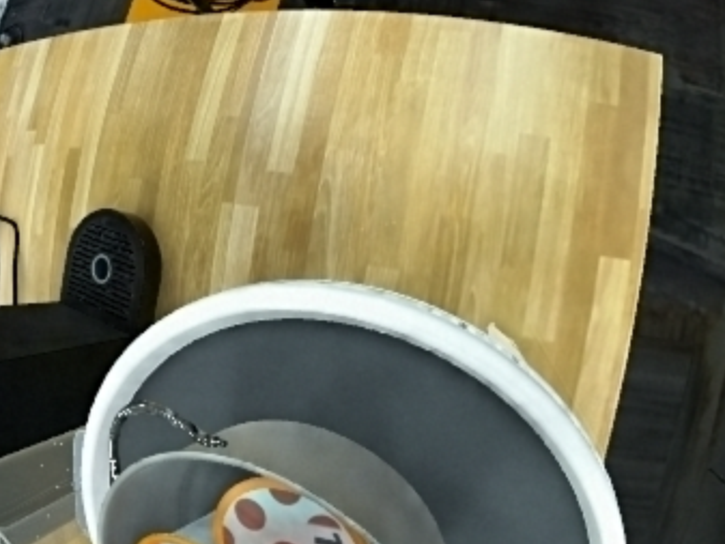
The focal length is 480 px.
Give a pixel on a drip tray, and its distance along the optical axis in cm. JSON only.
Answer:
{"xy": [93, 261], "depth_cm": 44.6}

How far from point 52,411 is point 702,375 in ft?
4.12

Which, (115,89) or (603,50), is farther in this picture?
(115,89)

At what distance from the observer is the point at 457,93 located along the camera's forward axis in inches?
15.18

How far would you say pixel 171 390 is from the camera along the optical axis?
0.765 feet

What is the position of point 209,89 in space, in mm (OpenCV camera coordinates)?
(-158, -180, 447)

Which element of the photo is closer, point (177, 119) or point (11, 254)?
point (177, 119)

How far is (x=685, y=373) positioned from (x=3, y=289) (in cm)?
135.5

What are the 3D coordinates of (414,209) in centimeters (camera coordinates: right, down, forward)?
(4.2, -5.1, 39.4)

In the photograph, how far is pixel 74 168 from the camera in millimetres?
495

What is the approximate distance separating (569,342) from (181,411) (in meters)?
0.29

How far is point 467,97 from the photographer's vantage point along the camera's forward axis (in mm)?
383

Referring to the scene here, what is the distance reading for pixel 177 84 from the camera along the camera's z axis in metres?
0.46

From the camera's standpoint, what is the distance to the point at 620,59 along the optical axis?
13.75 inches

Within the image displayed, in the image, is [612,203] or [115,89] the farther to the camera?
[115,89]

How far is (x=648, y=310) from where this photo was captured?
993mm

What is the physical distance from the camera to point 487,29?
1.244 feet

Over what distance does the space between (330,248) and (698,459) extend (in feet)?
3.72
